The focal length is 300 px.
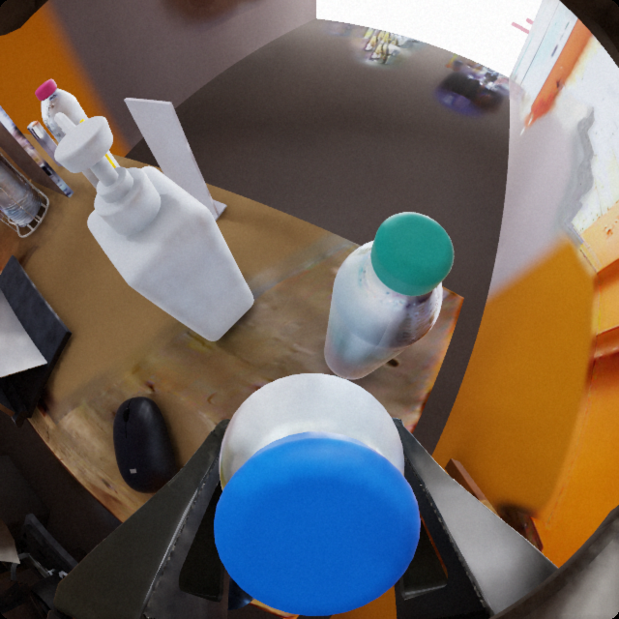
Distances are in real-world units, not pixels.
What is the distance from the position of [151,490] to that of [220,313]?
0.176 meters

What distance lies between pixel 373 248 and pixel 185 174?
248 millimetres

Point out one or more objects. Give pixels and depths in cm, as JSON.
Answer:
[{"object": "black mouse", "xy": [153, 468], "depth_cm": 20.8}, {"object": "white pump bottle", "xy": [214, 300], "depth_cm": 20.8}, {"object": "white sign stand", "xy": [188, 174], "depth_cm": 25.7}]

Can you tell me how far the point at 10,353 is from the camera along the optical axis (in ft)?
0.724

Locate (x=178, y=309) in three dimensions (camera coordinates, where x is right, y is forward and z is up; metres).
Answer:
(-0.084, 0.178, 0.000)

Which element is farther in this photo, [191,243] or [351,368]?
[351,368]

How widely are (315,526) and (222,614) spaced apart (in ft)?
0.253

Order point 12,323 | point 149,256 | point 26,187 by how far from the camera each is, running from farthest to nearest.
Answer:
point 26,187, point 12,323, point 149,256

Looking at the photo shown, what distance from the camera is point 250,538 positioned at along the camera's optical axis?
28 millimetres

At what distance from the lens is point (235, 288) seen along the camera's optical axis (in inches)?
8.79

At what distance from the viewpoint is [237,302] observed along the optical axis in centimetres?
24.2

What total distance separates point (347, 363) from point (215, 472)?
0.126 meters

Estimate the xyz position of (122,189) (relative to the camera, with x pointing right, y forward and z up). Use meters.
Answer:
(-0.090, 0.117, 0.058)

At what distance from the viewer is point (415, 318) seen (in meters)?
0.108

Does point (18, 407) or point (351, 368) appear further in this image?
point (18, 407)

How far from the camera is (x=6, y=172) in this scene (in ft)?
0.808

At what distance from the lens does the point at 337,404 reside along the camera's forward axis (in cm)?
6.1

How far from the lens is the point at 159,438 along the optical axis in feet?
0.741
